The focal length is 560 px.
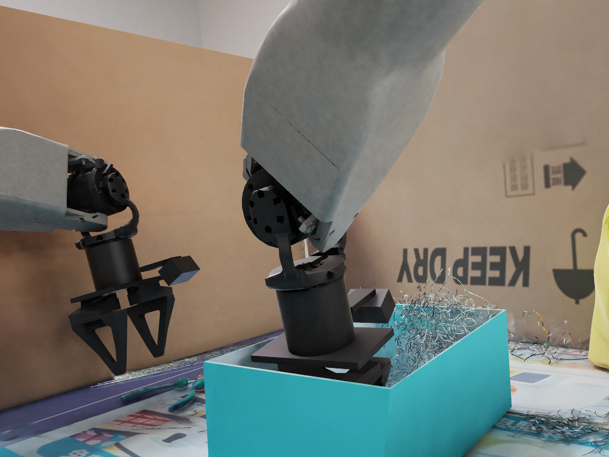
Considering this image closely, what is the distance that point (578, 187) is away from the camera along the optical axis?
76.7cm

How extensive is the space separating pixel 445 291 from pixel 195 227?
44.8 centimetres

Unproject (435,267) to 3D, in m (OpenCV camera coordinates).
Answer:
(0.225, 0.067, 0.960)

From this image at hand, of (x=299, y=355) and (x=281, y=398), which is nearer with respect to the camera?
(x=281, y=398)

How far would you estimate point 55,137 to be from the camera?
0.836 m

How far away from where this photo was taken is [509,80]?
2.739ft

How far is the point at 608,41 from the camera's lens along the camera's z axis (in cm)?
72.3

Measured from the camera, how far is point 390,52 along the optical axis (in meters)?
0.288

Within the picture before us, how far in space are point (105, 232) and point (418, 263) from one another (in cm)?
52.4

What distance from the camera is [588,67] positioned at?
0.745 meters

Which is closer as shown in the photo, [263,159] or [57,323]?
[263,159]

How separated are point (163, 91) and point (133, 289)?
1.396 ft

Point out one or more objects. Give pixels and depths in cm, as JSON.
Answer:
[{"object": "teal handled pliers", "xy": [183, 382], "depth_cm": 76.2}]

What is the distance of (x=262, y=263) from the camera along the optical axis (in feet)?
3.622

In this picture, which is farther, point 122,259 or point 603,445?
point 122,259

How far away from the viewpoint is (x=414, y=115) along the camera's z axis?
0.354 m

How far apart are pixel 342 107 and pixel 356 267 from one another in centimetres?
81.1

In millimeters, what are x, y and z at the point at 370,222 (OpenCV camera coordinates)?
(127, -11, 1070)
